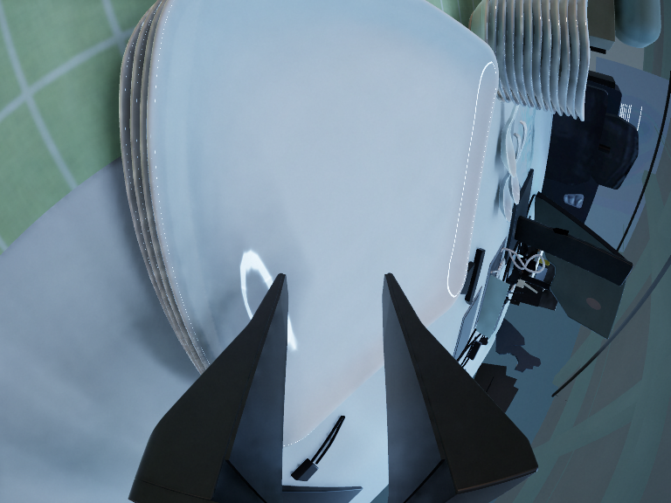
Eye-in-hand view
Prompt: Has the point at (216, 313) got more than 200 mm of space between it and the camera?
Response: nope

Prompt: Depth check: is the spoon located at (510, 165) in front of the point at (140, 199) from the camera's point of view?
Response: nope

Prompt: Nearer to camera: the point at (199, 205), or the point at (468, 189)? Reply in plain English.
Response: Of the point at (199, 205) and the point at (468, 189), nearest the camera position is the point at (199, 205).

Prompt: Estimate the distance from the camera to the point at (388, 375). Reply in plain English.
Response: The distance from the camera to the point at (388, 375) is 97 mm.

Prompt: Figure out whether the point at (460, 255) or the point at (480, 219) is nearer the camera. Reply in plain English.
Response: Measured from the camera, the closer of the point at (480, 219) and the point at (460, 255) is the point at (460, 255).

